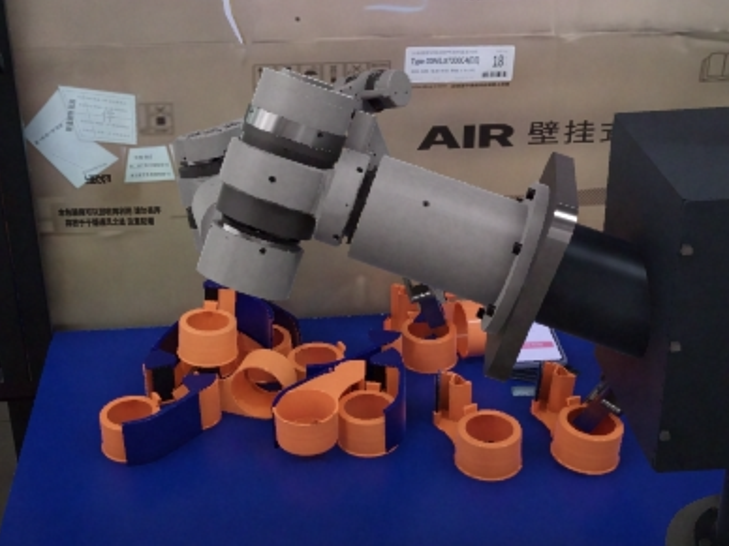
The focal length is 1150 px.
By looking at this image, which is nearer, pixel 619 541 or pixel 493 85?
pixel 619 541

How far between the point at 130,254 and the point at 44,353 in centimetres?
19.9

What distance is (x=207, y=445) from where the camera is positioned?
144.3 centimetres

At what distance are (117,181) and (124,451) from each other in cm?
40.4

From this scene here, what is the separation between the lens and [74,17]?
58.51 inches

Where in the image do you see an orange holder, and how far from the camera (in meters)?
(605,449), 1.374 meters

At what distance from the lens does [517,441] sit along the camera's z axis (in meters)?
1.377

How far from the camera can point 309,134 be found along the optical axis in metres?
0.826

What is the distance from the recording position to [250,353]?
4.925 ft

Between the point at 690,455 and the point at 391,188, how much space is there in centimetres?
28.4

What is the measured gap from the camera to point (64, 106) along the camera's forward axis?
5.035 feet

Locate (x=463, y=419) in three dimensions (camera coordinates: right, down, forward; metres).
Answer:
(0.118, 0.176, 1.409)

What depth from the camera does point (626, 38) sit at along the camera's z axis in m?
1.569

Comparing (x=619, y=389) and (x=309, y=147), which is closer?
(x=309, y=147)

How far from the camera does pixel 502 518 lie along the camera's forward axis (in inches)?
52.12

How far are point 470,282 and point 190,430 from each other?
2.291 feet

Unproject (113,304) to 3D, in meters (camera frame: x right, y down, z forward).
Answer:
(-0.370, 0.048, 1.685)

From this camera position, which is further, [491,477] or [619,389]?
[491,477]
